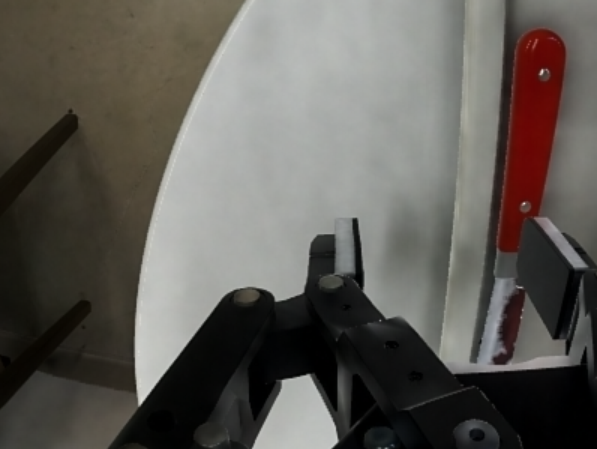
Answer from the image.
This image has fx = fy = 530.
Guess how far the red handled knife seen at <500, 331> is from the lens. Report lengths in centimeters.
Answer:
22.0 cm
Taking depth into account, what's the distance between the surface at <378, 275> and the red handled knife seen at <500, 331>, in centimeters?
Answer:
6.0 cm
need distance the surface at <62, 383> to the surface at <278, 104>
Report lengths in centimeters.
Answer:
115.9 cm
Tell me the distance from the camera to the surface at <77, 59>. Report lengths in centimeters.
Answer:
92.3 cm
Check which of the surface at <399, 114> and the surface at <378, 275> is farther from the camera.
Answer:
the surface at <378, 275>
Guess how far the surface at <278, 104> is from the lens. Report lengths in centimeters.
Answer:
19.4 cm
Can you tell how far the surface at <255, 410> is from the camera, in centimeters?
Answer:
11.3 cm
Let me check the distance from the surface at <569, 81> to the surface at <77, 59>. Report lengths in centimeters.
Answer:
94.7 cm
